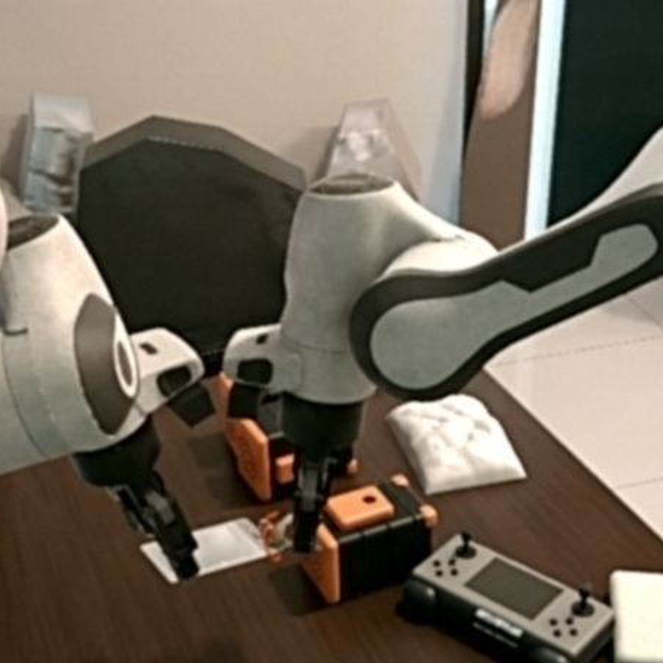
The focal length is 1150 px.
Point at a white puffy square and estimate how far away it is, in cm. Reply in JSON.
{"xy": [455, 428], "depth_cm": 139.2}
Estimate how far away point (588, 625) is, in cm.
110.5
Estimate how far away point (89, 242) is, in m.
2.476
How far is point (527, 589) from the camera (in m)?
1.151
